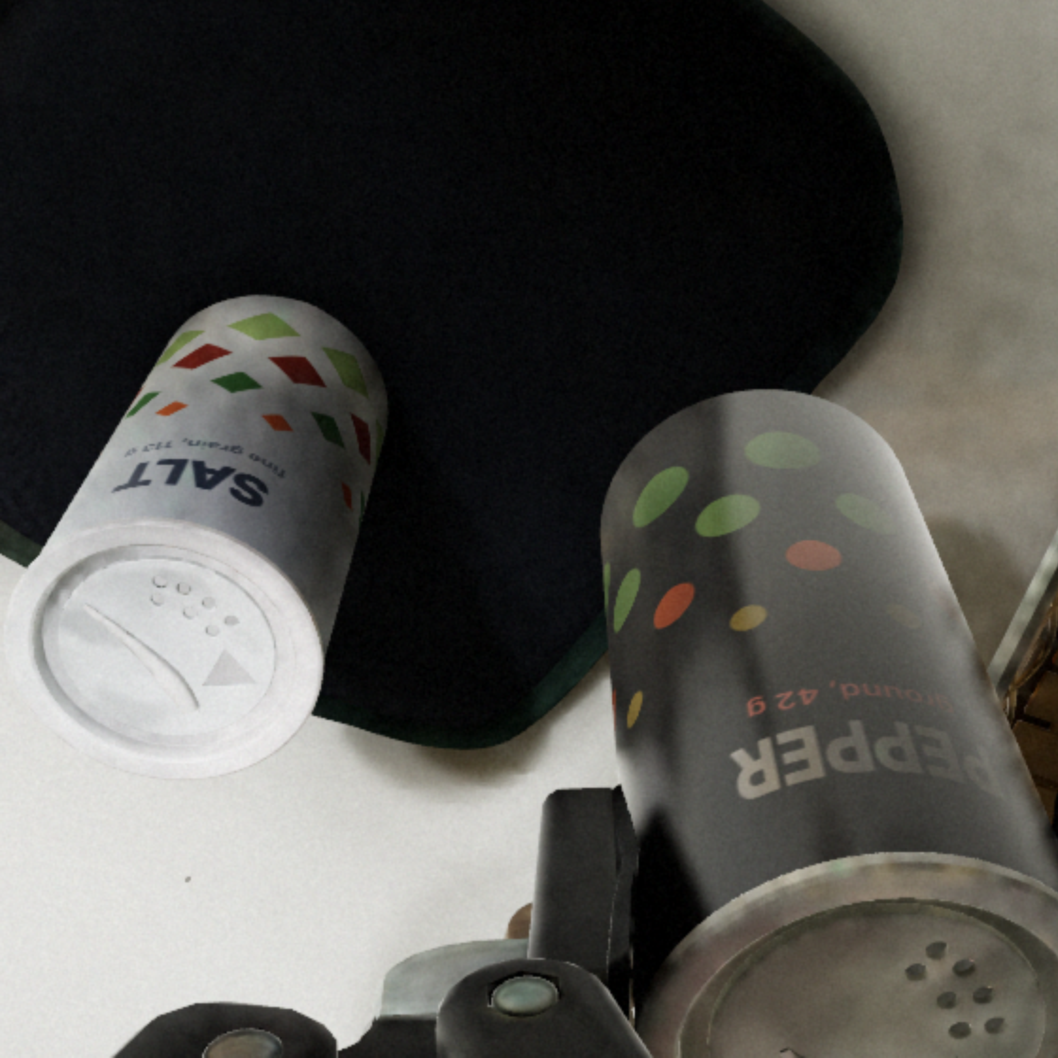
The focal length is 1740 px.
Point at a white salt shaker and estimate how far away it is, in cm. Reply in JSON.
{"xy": [203, 620], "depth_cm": 23.2}
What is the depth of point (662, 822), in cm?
15.5
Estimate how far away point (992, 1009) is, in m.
0.146
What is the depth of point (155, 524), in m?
0.223
